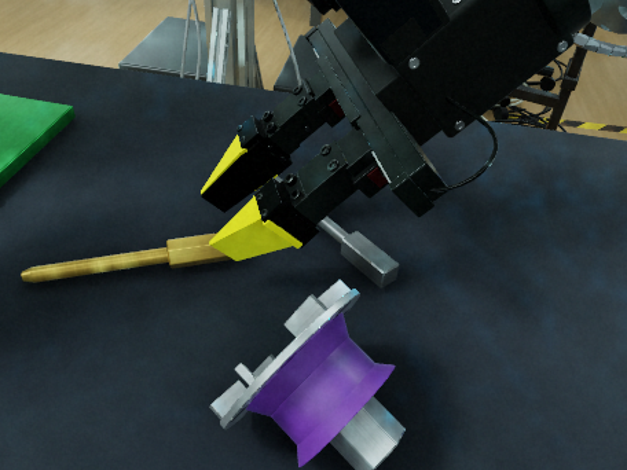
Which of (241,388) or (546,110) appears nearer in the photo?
(241,388)

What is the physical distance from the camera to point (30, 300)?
27.3 centimetres

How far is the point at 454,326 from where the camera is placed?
0.905ft

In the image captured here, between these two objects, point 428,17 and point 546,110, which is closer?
point 428,17

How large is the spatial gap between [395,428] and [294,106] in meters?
0.16

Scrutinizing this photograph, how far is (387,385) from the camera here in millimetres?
248

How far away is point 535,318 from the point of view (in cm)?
28.3

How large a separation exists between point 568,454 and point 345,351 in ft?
0.36

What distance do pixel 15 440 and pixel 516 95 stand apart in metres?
1.45

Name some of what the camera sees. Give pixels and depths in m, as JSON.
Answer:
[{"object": "grey rod", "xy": [358, 243], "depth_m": 0.298}, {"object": "pulley", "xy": [311, 375], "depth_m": 0.193}, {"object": "desk", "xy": [539, 98], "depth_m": 1.413}]

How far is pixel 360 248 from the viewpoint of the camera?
296mm

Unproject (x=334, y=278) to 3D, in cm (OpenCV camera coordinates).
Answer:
(1.1, 2.3, 29.6)

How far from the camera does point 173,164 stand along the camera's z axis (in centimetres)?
36.3

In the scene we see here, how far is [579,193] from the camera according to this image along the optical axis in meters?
0.37

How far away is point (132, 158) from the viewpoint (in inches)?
14.36

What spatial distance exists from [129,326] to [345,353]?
0.386ft

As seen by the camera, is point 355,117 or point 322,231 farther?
point 322,231

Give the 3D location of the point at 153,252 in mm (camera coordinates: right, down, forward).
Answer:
(-82, 9, 287)
